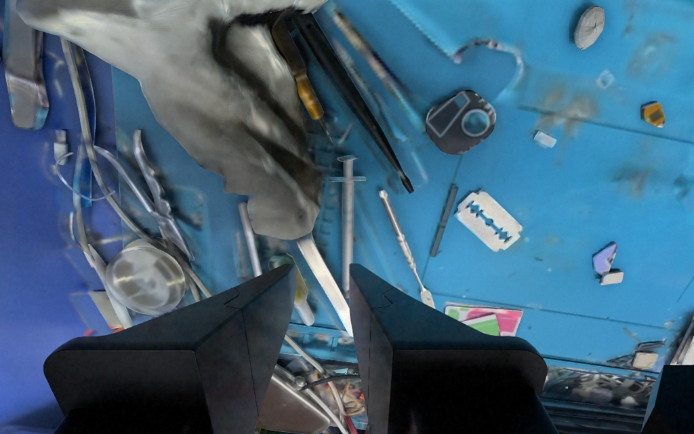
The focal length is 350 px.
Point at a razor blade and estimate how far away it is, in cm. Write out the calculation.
Pixel: (488, 205)
Edge pixels: (475, 235), (502, 207)
Apparent size = √((502 - 475)² + (235 - 207)²) = 39 px
True size ≈ 2.2 cm
Depth = focal length · true size / apparent size = 350 · 2.2 / 39 = 19.7 cm
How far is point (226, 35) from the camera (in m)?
0.14
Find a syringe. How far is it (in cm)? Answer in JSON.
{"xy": [348, 230], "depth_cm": 20.1}
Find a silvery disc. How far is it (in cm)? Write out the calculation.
Pixel: (139, 290)
Edge pixels: (113, 257), (178, 302)
Apparent size = √((178 - 113)² + (302 - 257)²) = 79 px
True size ≈ 4.3 cm
Depth = focal length · true size / apparent size = 350 · 4.3 / 79 = 19.1 cm
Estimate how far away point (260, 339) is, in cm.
9.7
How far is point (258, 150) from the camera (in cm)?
15.5
